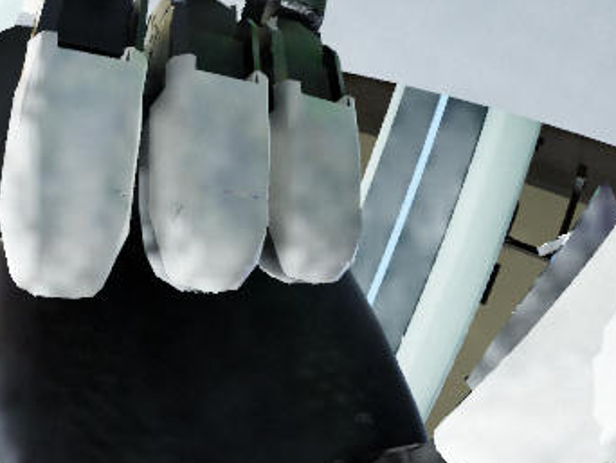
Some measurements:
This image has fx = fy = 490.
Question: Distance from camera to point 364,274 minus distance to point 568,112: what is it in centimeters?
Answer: Point 364,274 is 30.2 cm farther back.

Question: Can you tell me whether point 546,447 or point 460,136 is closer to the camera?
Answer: Point 546,447 sits closer.

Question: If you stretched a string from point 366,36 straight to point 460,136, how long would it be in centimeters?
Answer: Estimated: 28.0 cm.

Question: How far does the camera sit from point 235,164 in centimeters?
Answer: Maybe 6.4 cm.

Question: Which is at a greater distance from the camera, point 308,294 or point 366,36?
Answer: It's point 366,36.

